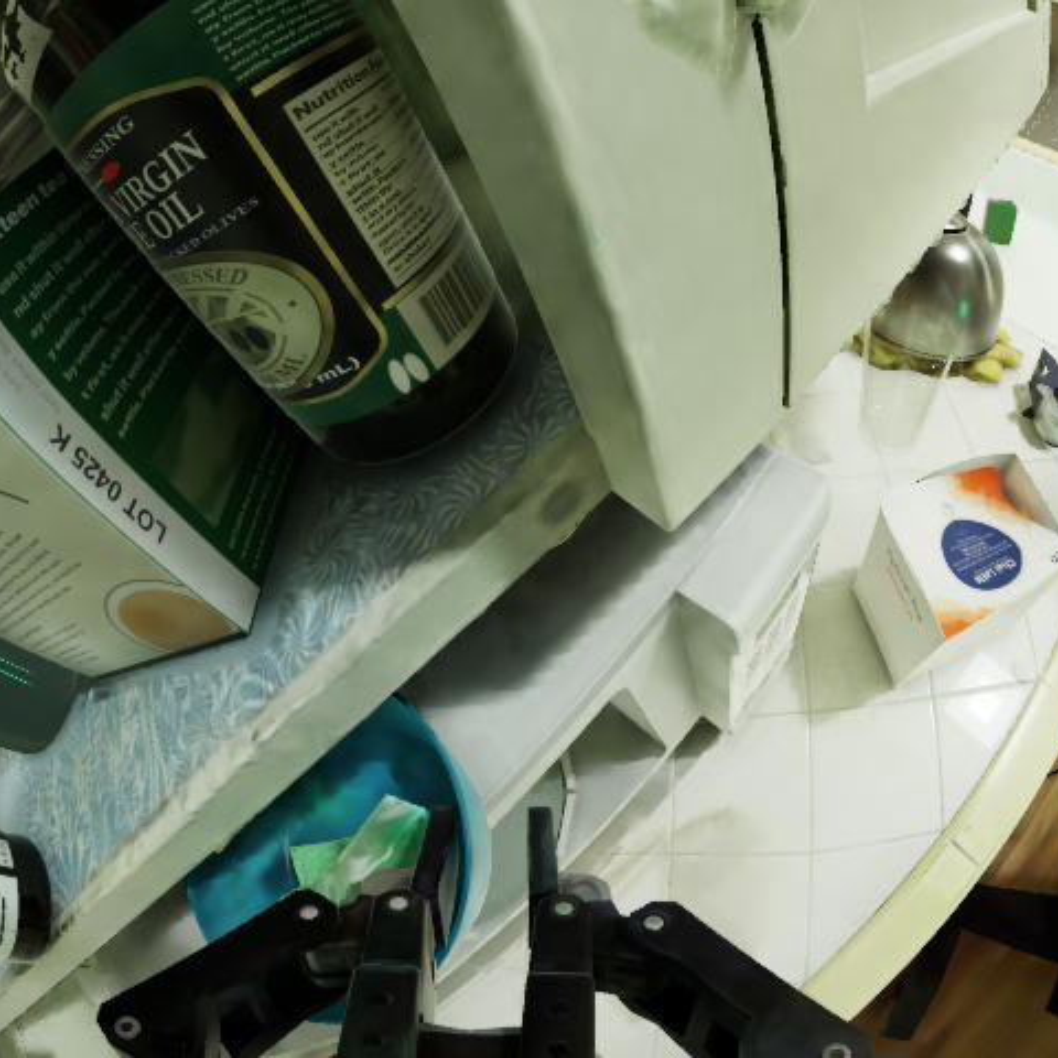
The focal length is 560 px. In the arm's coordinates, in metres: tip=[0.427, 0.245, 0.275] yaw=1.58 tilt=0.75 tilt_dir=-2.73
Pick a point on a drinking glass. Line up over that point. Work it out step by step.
Drinking glass: at (898, 386)
Where the gripper would land: (641, 833)
Offset right in the image ≈ 0.271 m
Offset up in the image ≈ 0.300 m
Image right, in the arm's axes = (cos(yaw), sin(yaw)) = (cos(1.58), sin(1.58)) = (-0.009, 1.000)
Image up, in the arm's axes = (-sin(yaw), cos(yaw)) = (-1.000, -0.009)
Move = offset right × image right + offset up × image up = 0.271 × (-0.009, 1.000) + 0.300 × (-1.000, -0.009) = (-0.302, 0.268) m
New position = tip + move = (0.427, 0.245) + (-0.302, 0.268) = (0.125, 0.513) m
Length of the move = √((-0.302)² + 0.268²) = 0.404 m
Lined up already (within 0.02 m)? 0.404 ≥ 0.02, so no
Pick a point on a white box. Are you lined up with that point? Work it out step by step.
White box: at (913, 576)
Where the gripper would land: (641, 833)
Offset right in the image ≈ 0.207 m
Offset up in the image ≈ 0.126 m
Image right, in the arm's axes = (cos(yaw), sin(yaw)) = (cos(1.58), sin(1.58)) = (-0.009, 1.000)
Image up, in the arm's axes = (-sin(yaw), cos(yaw)) = (-1.000, -0.009)
Move = offset right × image right + offset up × image up = 0.207 × (-0.009, 1.000) + 0.126 × (-1.000, -0.009) = (-0.128, 0.206) m
New position = tip + move = (0.427, 0.245) + (-0.128, 0.206) = (0.299, 0.451) m
Length of the move = √((-0.128)² + 0.206²) = 0.243 m
Lined up (within 0.02 m)? 0.243 ≥ 0.02, so no
